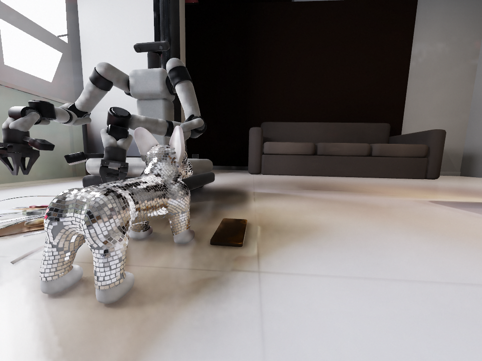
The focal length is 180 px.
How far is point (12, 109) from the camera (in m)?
0.580
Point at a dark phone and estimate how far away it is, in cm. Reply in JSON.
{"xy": [223, 237], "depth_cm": 41.4}
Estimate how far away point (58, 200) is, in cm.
23.0
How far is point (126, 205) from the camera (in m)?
0.252
